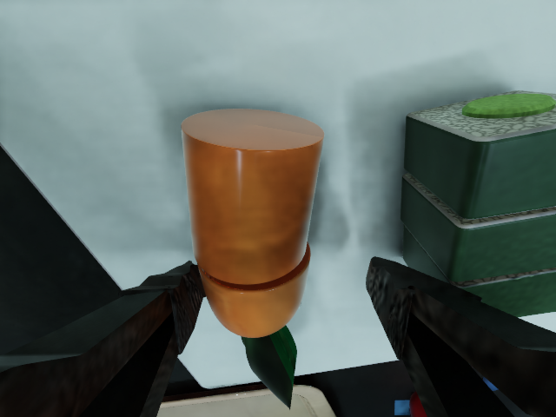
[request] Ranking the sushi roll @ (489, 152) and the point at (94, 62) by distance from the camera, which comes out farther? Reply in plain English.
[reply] Given the sushi roll @ (489, 152) and the point at (94, 62), the farther one from the lens is the point at (94, 62).
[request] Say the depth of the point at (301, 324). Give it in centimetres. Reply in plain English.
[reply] The point at (301, 324) sits 14.3 cm from the camera.
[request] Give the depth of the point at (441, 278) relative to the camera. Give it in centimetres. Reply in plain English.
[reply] From the viewpoint of this photo, the point at (441, 278) is 8.3 cm away.
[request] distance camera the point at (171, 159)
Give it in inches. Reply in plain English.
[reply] Along the camera's viewing axis, the point at (171, 159) is 3.7 in out.
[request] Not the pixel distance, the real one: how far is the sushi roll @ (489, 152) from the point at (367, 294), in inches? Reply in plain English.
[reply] The segment joining the sushi roll @ (489, 152) and the point at (367, 294) has a length of 3.8 in.
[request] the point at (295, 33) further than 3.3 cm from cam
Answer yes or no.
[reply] Yes
